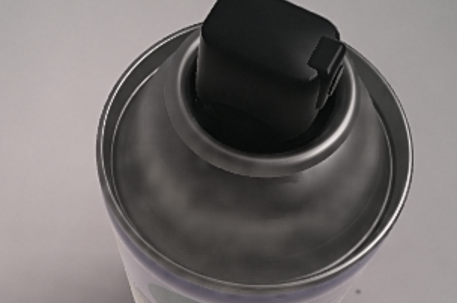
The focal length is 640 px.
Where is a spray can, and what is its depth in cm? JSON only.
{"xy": [236, 173], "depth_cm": 10.0}
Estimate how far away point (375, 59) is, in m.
0.29
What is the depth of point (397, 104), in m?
0.12
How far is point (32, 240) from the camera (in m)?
0.26
